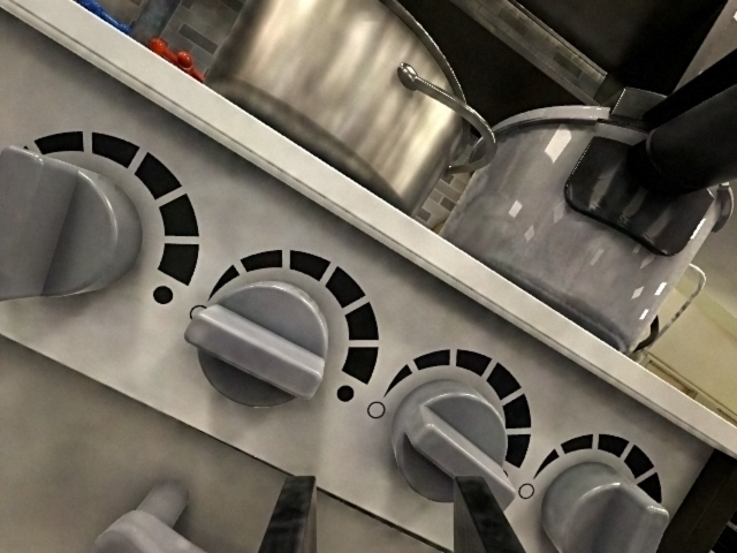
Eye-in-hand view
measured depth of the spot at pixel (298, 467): 10.8 cm
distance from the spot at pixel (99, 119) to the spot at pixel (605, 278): 19.1 cm
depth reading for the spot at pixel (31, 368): 10.0 cm
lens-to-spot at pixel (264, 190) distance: 10.0 cm
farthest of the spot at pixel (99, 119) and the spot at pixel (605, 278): The spot at pixel (605, 278)
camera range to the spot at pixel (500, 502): 9.1 cm
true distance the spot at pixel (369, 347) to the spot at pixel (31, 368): 11.5 cm
